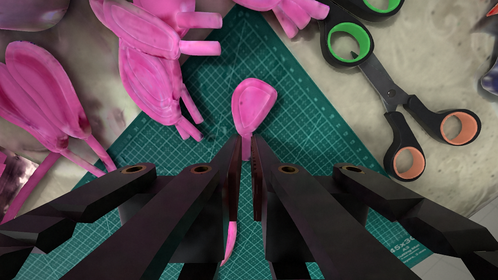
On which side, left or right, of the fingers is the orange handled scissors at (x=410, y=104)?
Right.
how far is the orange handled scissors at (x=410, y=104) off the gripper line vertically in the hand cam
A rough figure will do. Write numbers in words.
Three centimetres up.
